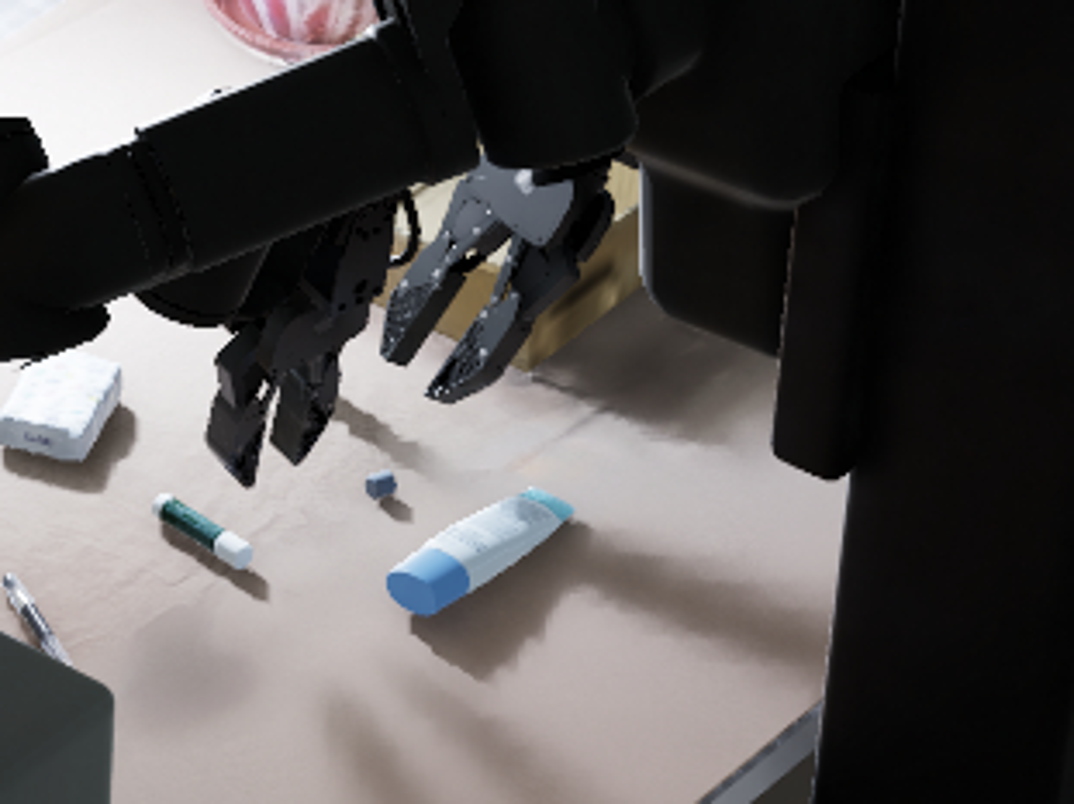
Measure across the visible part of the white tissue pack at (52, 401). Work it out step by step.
Real span ≈ 6.0 cm
Edges: (14, 390), (106, 417)
Apparent span = √((106 − 14)² + (417 − 390)²) = 96 px
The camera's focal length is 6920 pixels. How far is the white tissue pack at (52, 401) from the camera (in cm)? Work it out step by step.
Depth = focal length × real span ÷ apparent span = 6920 × 6.0 ÷ 96 = 432.5 cm
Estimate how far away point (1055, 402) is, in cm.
386.4
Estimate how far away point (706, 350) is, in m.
4.470
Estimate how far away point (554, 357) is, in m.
4.447
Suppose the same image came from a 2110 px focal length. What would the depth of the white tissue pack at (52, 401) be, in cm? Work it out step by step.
Depth = focal length × real span ÷ apparent span = 2110 × 6.0 ÷ 96 = 131.9 cm
